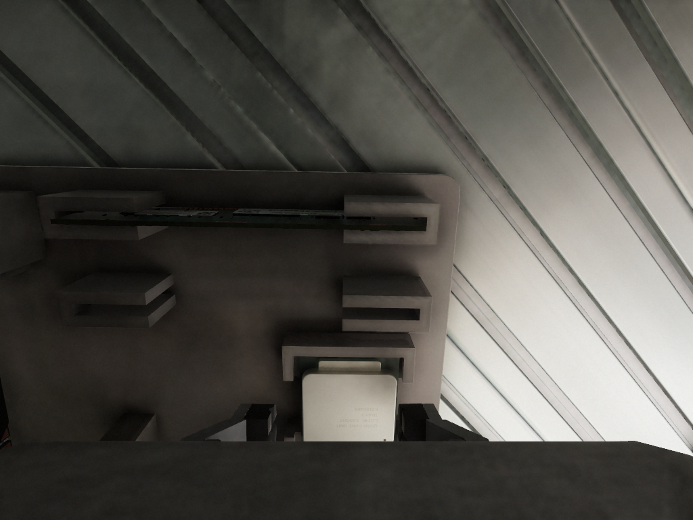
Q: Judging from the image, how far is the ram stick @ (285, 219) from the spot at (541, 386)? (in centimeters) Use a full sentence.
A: The ram stick @ (285, 219) and the spot at (541, 386) sit about 16.9 centimeters from each other.
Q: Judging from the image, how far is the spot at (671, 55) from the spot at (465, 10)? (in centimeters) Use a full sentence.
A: The spot at (671, 55) and the spot at (465, 10) sit about 8.6 centimeters from each other.
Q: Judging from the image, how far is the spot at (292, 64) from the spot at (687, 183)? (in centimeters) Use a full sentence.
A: The spot at (292, 64) and the spot at (687, 183) sit about 17.8 centimeters from each other.
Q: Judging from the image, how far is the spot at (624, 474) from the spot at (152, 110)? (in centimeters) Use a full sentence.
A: The spot at (624, 474) and the spot at (152, 110) sit about 20.0 centimeters from each other.
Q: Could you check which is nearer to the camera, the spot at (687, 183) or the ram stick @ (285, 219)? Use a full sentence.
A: Weighing the spot at (687, 183) against the ram stick @ (285, 219) for camera distance, the nearer is the ram stick @ (285, 219).
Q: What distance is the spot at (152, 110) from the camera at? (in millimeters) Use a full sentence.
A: In camera coordinates, the spot at (152, 110) has a depth of 159 millimeters.
